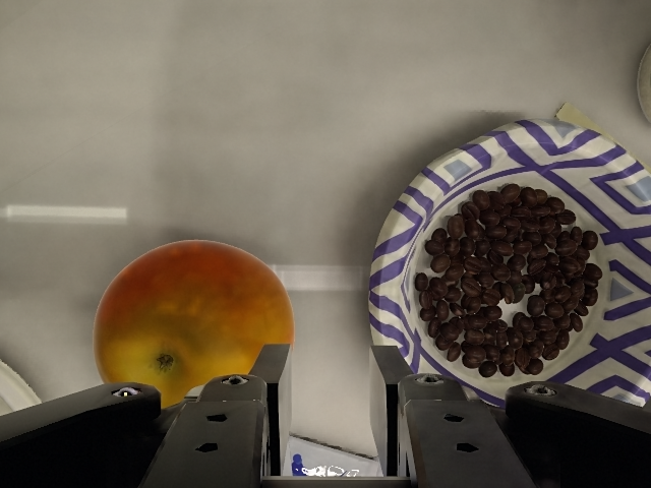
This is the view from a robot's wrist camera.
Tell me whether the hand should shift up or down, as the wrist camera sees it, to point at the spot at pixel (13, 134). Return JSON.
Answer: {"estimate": "up"}
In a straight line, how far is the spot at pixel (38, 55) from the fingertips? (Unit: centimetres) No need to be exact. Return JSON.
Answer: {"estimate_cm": 19}
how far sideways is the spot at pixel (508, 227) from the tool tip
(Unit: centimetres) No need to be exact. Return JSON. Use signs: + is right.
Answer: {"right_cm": 9}
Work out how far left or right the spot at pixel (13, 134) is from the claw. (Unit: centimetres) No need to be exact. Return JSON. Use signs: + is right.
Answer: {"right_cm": -13}
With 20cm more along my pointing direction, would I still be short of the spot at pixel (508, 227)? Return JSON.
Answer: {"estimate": false}
